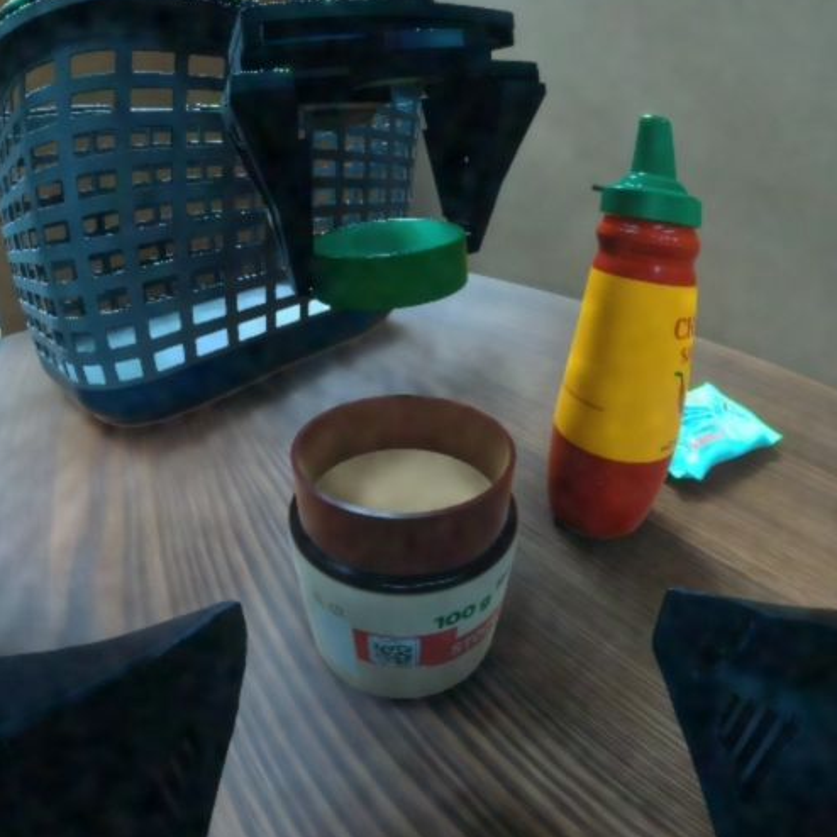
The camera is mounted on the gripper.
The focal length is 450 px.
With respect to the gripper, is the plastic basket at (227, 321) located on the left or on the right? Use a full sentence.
With the gripper as reference, the plastic basket at (227, 321) sits to the left.
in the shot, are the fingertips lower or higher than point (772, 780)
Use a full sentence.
In the shot, the fingertips appear higher than point (772, 780).
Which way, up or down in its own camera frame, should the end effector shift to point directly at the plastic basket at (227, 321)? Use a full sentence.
In image space, the end effector points at the plastic basket at (227, 321) after moving up.
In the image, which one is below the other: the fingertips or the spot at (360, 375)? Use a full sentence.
In the image, the fingertips are below the spot at (360, 375).
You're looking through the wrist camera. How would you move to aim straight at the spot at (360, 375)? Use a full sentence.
Depth aside, aligning with the spot at (360, 375) needs a move of 0.05 m to the left and 0.02 m up.
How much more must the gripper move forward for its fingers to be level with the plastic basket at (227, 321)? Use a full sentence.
The gripper's remaining advance to be level with the plastic basket at (227, 321) is 0.23 m.
